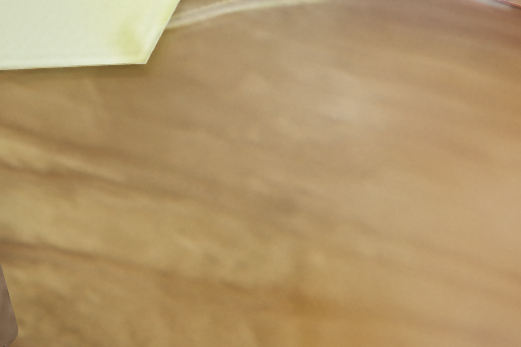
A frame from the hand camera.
1. Test item: indicate whether pixel x=20, y=3 is located left or right of the gripper. Reply in plain English.
For pixel x=20, y=3, it's left.
2. Need the left-right offset of pixel x=69, y=58 wrt the fingertips. Reply in plain English.
Best guess: 5.9 cm left.
3. 6 cm forward along the gripper axis — would that still leave it short of pixel x=69, y=58? Write 1 for yes and 0 for no.
1
4. Could you estimate how far pixel x=20, y=3 is from the camera? Reply in plain English.
14.5 cm from the camera.
